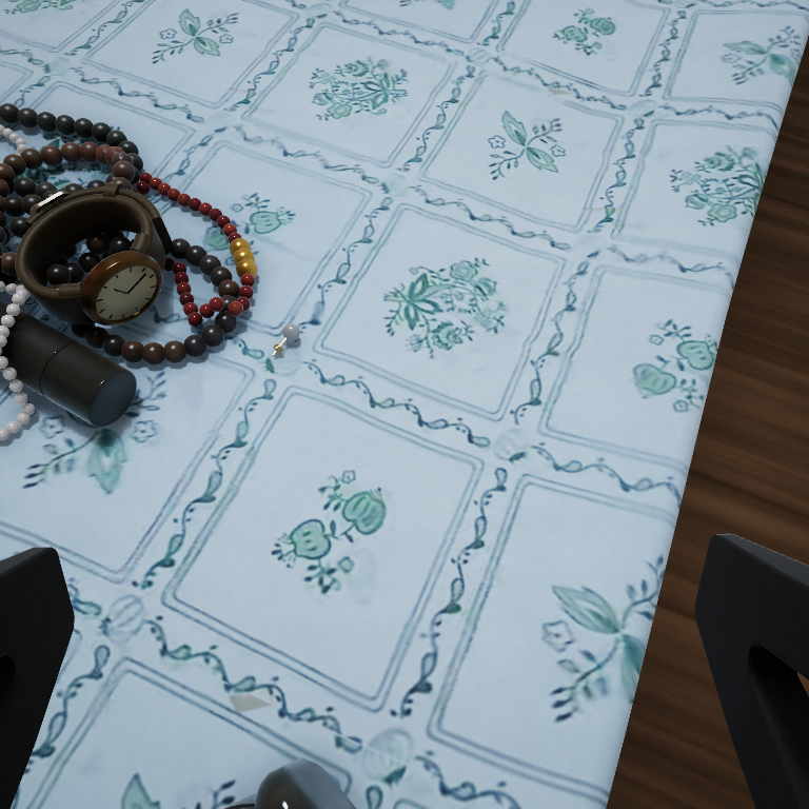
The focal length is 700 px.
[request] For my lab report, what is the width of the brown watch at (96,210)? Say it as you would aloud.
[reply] five centimetres
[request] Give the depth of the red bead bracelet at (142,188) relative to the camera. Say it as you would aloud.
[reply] twenty-nine centimetres
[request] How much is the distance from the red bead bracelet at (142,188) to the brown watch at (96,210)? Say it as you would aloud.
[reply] four centimetres
